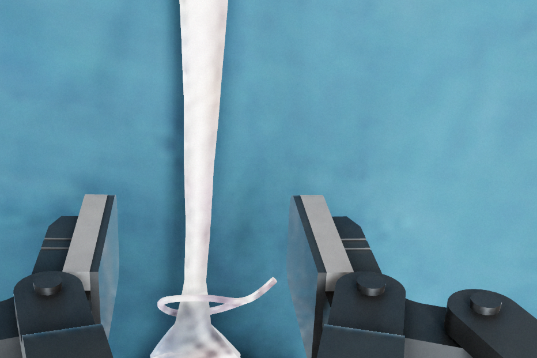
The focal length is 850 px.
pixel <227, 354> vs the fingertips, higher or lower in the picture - Lower
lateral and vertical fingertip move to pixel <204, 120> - Right by 0 cm / up by 2 cm
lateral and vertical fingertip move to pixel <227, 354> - Right by 1 cm / down by 5 cm
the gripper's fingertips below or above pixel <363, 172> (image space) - Below
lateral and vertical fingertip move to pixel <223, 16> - Right by 0 cm / up by 4 cm
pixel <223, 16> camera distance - 20 cm
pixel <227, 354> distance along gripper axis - 2 cm
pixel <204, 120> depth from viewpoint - 20 cm
